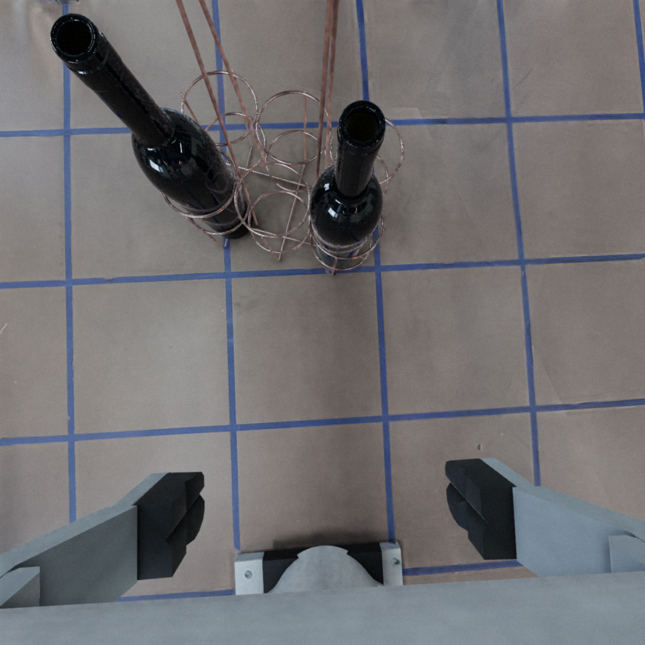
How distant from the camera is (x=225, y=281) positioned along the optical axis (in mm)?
387

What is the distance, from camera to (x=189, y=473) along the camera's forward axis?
74 mm

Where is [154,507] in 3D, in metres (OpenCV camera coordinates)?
(-0.042, 0.046, 0.061)

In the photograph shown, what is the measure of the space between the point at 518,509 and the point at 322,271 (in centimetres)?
35.8

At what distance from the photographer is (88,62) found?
13.5 cm

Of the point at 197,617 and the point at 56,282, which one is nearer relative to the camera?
the point at 197,617

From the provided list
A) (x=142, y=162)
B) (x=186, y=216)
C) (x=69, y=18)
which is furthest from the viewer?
(x=186, y=216)

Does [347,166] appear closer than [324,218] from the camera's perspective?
Yes

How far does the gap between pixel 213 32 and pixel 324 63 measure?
98mm

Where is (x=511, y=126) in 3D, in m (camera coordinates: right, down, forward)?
(0.314, -0.327, 0.407)

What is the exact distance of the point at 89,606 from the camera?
3.0 cm

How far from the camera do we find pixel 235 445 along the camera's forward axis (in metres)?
0.380

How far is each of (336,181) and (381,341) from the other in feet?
0.860

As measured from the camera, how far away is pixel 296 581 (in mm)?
323

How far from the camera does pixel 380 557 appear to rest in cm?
35.0

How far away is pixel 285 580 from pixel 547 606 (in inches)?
17.71

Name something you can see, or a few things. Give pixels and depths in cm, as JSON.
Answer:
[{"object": "copper wire rack", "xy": [334, 10], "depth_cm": 13.9}, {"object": "black wine bottle", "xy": [353, 184], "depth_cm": 17.5}]

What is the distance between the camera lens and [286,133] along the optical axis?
1.102ft
